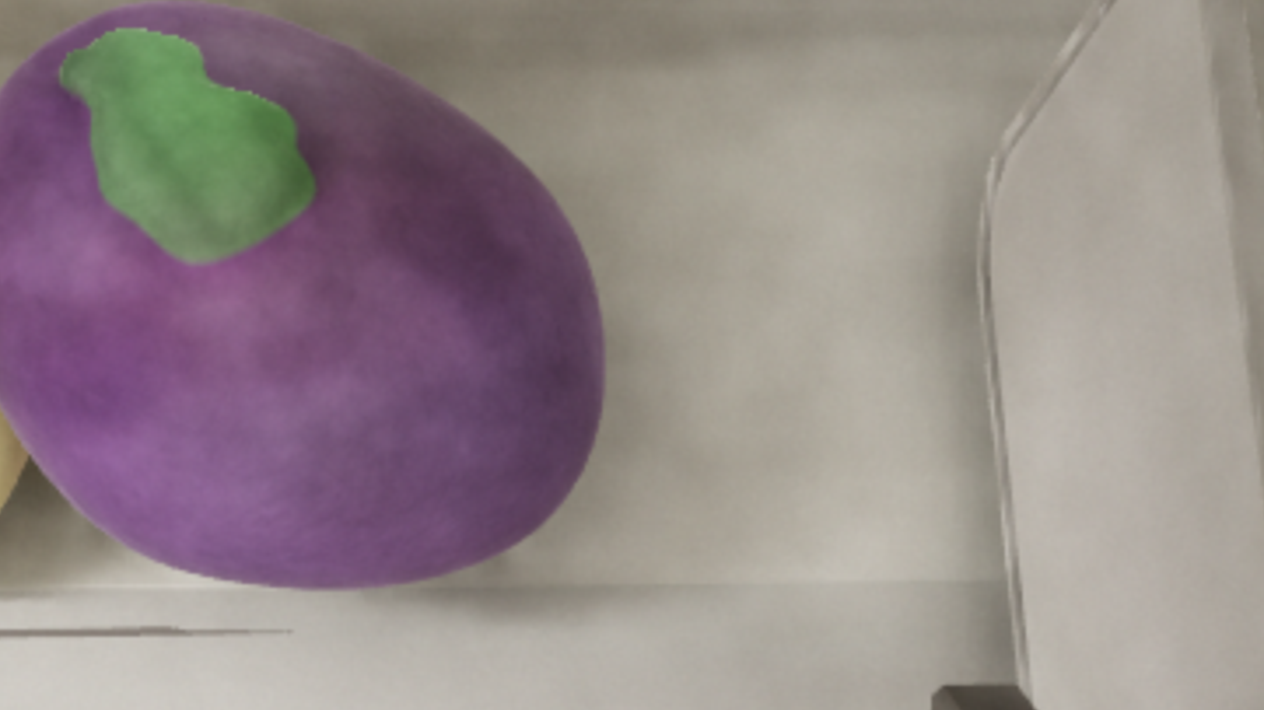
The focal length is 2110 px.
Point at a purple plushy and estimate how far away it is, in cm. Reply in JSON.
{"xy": [260, 215], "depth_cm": 22.9}
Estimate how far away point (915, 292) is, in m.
0.300
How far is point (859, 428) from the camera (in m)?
0.295
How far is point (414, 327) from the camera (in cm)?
23.4
